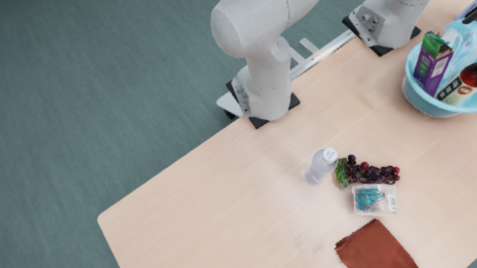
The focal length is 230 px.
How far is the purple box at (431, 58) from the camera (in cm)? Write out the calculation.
True size ≈ 14.2 cm
Endpoints: (419, 86), (441, 38)
Size in the image = √((441 − 419)² + (86 − 38)²) = 53 px
Distance = focal length × true size / size in the image = 230 × 14.2 / 53 = 61.6 cm
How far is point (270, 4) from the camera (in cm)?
39.4
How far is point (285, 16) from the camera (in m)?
0.419
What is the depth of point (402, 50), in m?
0.788
